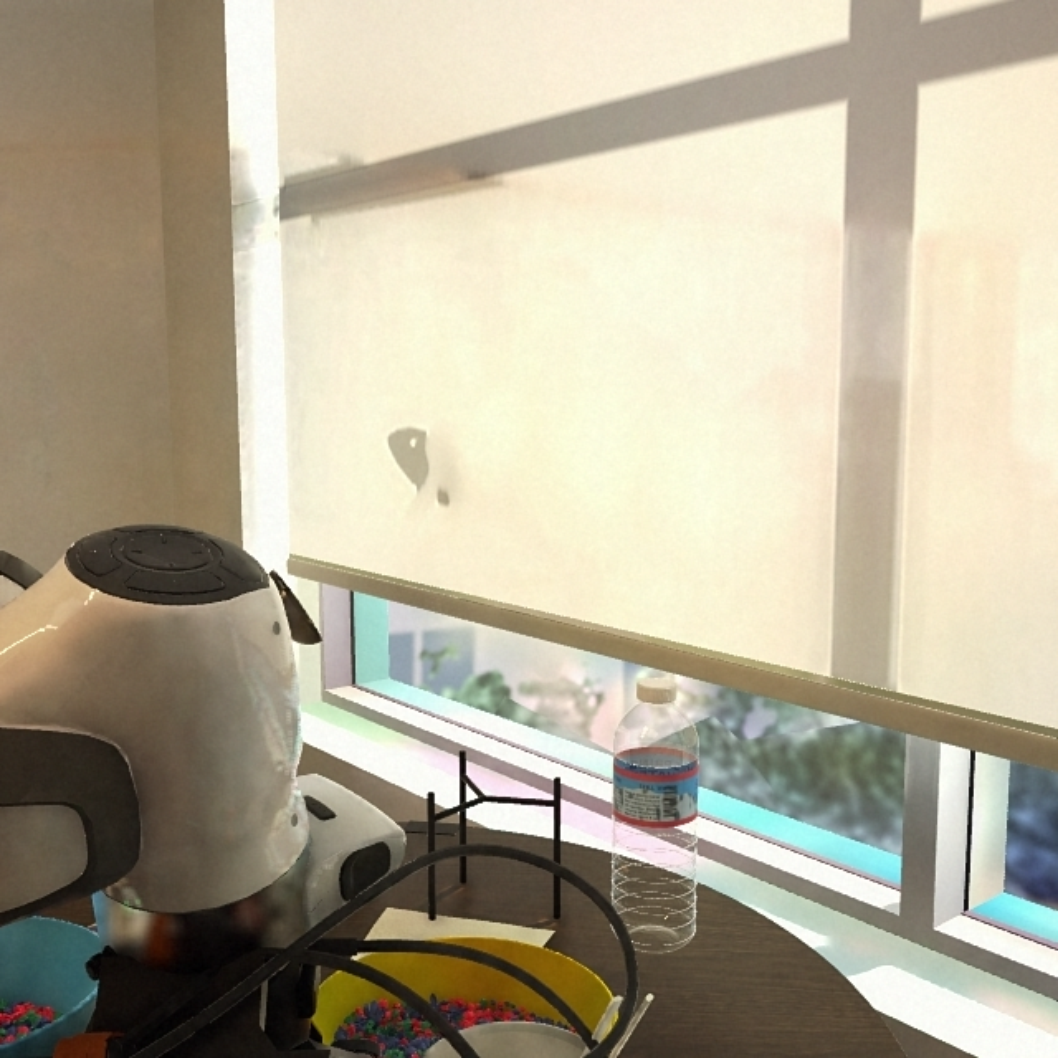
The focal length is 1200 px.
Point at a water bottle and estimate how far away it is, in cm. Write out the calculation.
Location: (657, 752)
Edge pixels: (655, 704), (655, 951)
Size in the image = 951 - 704 = 247 px
True size: about 17.9 cm
Distance from the camera = focal length * true size / size in the image = 1200 * 17.9 / 247 = 87.0 cm
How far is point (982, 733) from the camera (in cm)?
112.6
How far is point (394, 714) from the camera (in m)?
2.09
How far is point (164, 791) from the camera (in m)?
0.43
